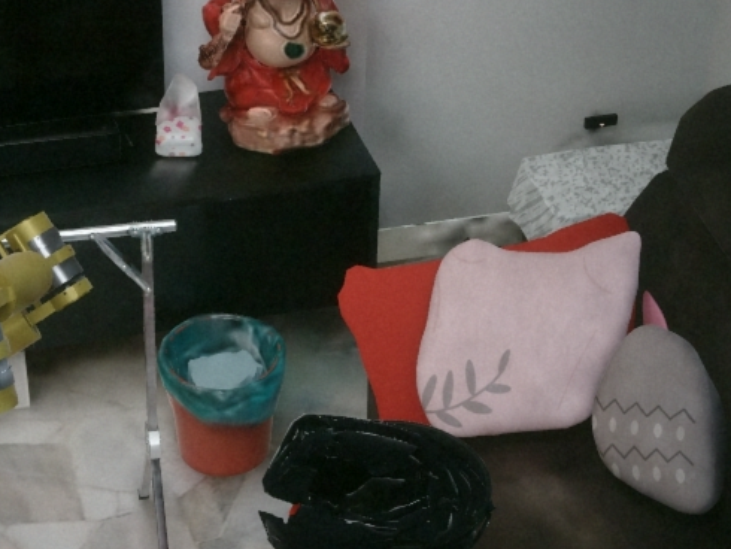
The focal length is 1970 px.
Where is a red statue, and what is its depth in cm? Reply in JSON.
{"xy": [281, 27], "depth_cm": 424.8}
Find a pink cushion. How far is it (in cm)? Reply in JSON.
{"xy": [473, 379], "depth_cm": 368.4}
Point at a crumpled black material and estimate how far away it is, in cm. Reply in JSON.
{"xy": [364, 539], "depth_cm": 302.2}
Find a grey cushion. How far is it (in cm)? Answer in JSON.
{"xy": [658, 393], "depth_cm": 354.9}
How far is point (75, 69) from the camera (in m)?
4.282
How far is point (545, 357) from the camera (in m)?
3.665
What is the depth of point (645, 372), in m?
3.578
